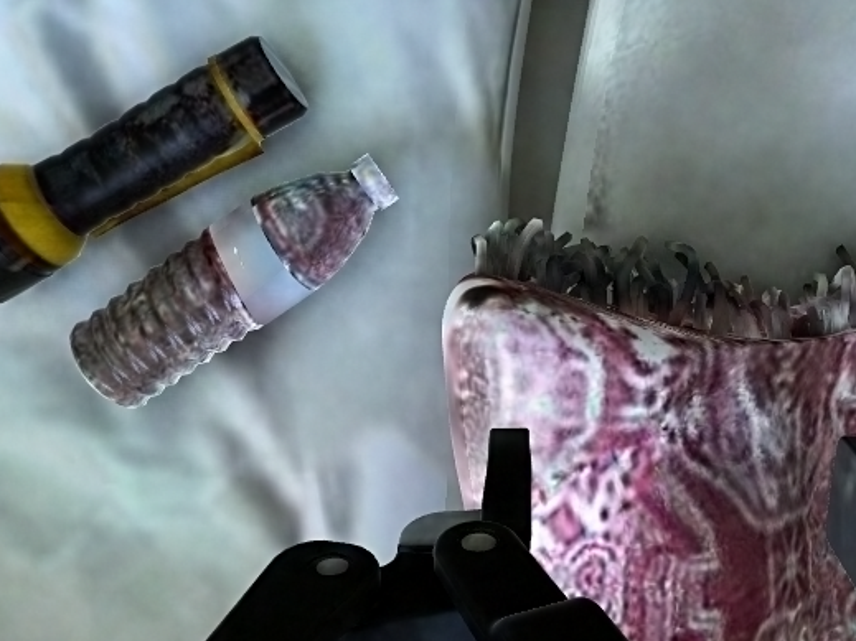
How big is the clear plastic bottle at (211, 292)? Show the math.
Actual size ≈ 17.8 cm
Edges: (86, 379), (363, 189)
Size in pixels = √((363 - 86)² + (379 - 189)²) = 336 px
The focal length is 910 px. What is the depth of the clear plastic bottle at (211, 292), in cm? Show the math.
Depth = focal length × actual size / size in pixels = 910 × 17.8 / 336 = 48.2 cm
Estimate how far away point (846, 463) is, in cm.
15.9
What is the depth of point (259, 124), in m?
0.49
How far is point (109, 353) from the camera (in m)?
0.48
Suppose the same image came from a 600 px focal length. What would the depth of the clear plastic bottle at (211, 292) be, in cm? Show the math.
Depth = focal length × actual size / size in pixels = 600 × 17.8 / 336 = 31.8 cm
